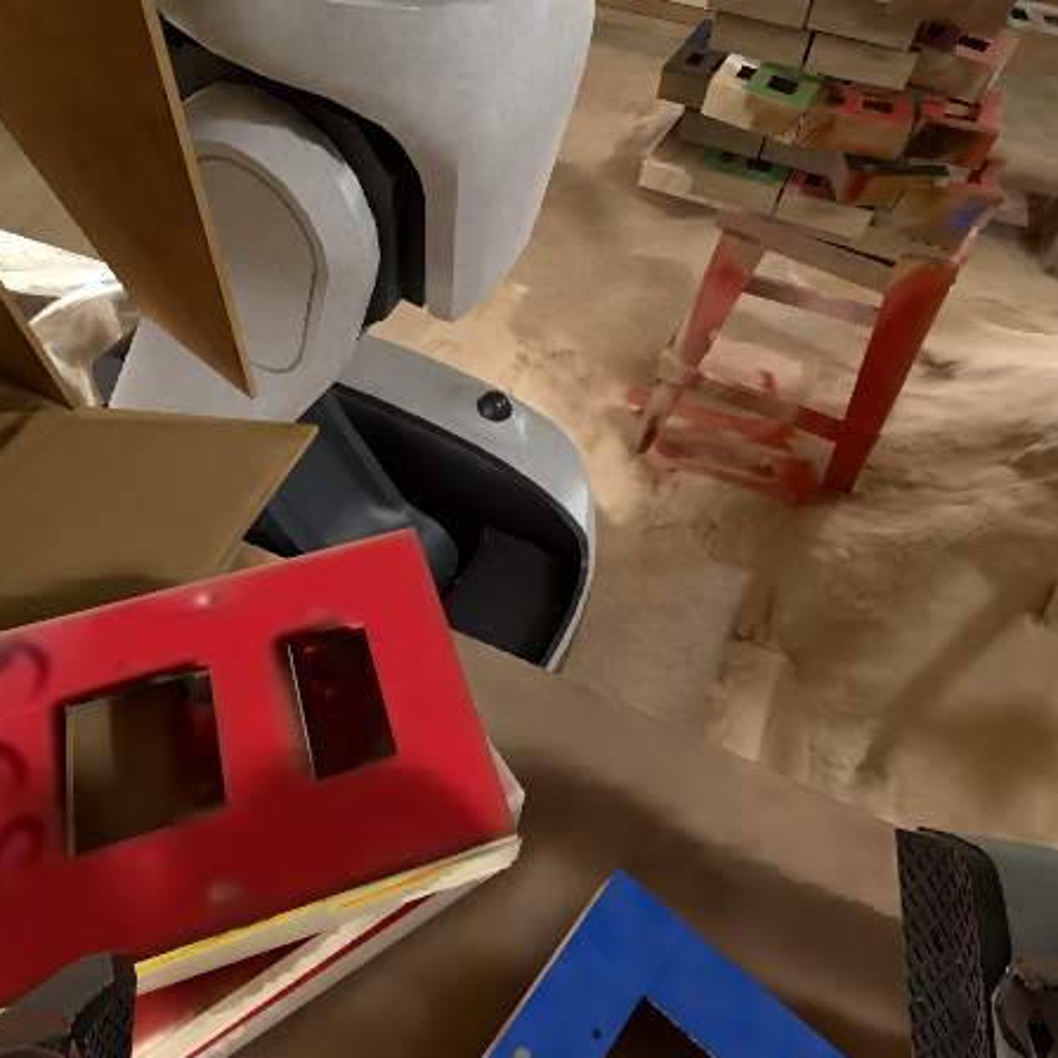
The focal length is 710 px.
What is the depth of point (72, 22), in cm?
22.3
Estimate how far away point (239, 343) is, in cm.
32.6
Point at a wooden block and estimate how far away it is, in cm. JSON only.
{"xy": [237, 1030], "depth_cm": 19.4}
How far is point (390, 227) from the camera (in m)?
0.404
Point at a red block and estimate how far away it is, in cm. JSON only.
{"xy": [128, 792], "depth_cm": 18.5}
